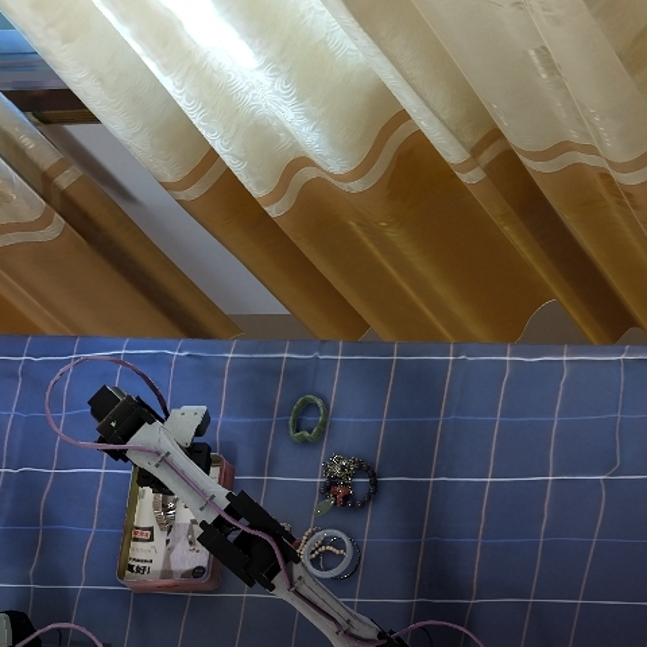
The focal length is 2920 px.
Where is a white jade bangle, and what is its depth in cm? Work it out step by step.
Location: (348, 554)
Endpoints: (303, 553), (352, 553)
Size in pixels = 352 − 303 = 49 px
Physical size ≈ 7.6 cm
Distance from the camera = focal length × physical size / size in pixels = 2920 × 7.6 / 49 = 452.9 cm
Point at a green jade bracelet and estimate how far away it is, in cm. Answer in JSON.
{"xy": [313, 438], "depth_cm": 441.7}
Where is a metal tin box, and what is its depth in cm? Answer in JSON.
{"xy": [212, 581], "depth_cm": 437.0}
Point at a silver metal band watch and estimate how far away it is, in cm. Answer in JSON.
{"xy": [162, 522], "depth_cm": 444.7}
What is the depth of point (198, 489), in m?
3.89
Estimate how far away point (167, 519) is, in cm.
445.5
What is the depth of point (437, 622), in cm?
405.6
